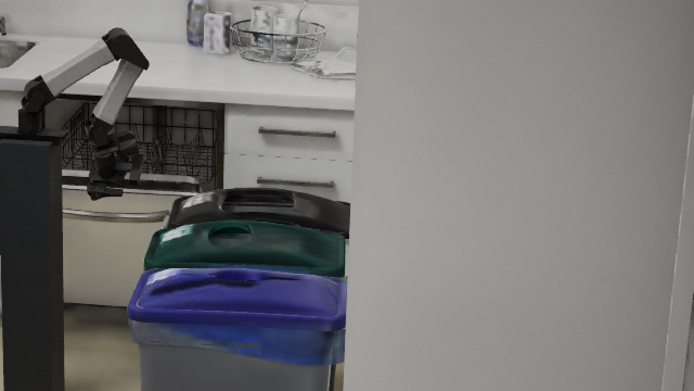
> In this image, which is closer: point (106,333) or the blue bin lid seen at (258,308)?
The closer one is the blue bin lid seen at (258,308).
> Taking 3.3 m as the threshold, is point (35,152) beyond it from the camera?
Yep.
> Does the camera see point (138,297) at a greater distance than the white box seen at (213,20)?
Nope.
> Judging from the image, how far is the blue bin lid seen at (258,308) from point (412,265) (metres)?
Around 0.41 m.
